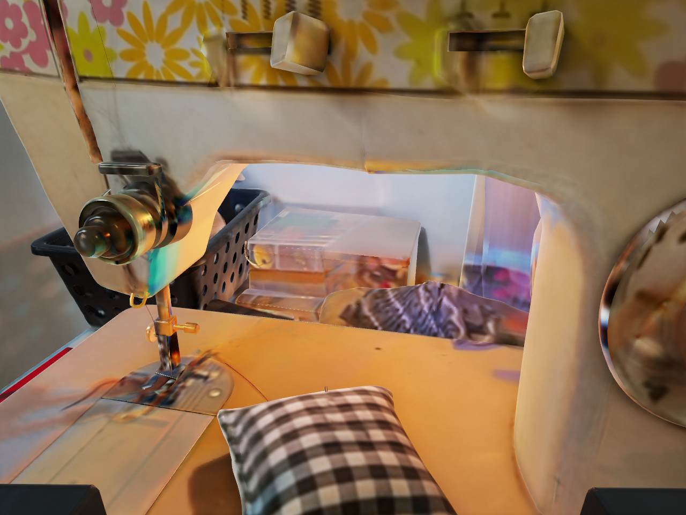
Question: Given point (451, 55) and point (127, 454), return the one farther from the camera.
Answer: point (127, 454)

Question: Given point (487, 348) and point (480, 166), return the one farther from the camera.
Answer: point (487, 348)

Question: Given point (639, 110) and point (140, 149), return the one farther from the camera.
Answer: point (140, 149)

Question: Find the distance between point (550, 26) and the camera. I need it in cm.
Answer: 11.7

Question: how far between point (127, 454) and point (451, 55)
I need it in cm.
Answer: 21.2

